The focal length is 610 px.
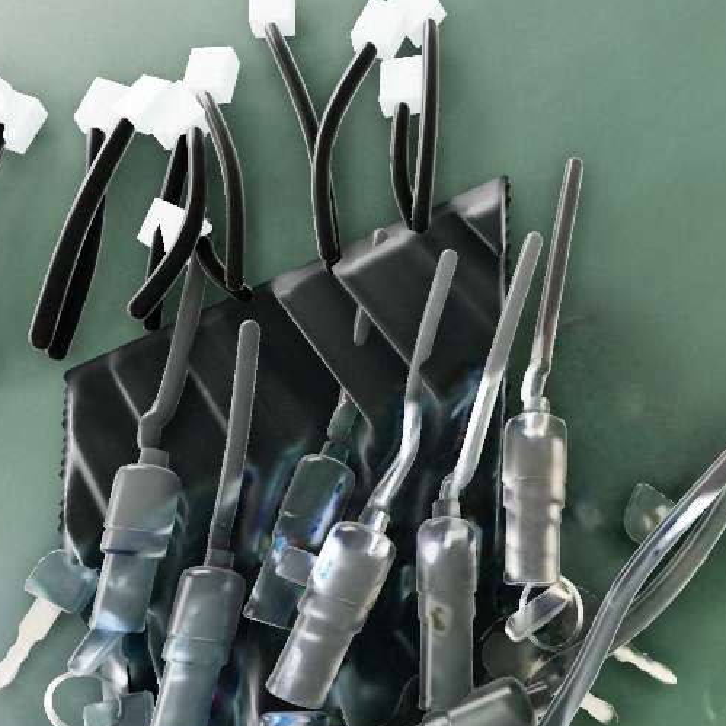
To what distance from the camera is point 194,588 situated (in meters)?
0.202

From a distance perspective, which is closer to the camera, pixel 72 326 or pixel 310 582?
pixel 310 582

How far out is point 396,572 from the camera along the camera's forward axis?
0.193 meters

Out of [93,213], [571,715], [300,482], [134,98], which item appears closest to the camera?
[571,715]

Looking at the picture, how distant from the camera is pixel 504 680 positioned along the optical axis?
0.521 ft

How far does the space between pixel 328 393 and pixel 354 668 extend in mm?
112

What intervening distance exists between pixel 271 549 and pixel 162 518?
4.3cm

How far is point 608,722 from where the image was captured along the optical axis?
0.570 ft

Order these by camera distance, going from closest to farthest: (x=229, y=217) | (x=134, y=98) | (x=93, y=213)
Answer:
(x=229, y=217), (x=93, y=213), (x=134, y=98)

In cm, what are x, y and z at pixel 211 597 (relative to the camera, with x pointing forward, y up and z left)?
(20.1, -7.8, 4.9)

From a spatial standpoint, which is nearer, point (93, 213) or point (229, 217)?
point (229, 217)

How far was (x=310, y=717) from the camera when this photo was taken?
16.8cm

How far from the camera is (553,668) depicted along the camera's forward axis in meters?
0.163

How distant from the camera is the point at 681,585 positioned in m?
0.172

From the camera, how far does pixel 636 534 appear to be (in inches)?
7.45

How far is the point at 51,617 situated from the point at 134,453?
0.066 m

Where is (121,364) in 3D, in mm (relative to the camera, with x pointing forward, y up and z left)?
(276, -5, 93)

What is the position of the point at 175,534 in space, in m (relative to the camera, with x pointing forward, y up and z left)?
(0.232, -0.065, 0.067)

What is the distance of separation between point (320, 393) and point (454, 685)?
0.429 feet

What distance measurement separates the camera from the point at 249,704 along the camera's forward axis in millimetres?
189

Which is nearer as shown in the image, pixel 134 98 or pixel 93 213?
pixel 93 213

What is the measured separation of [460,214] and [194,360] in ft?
0.400

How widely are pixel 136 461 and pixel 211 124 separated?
0.486 ft
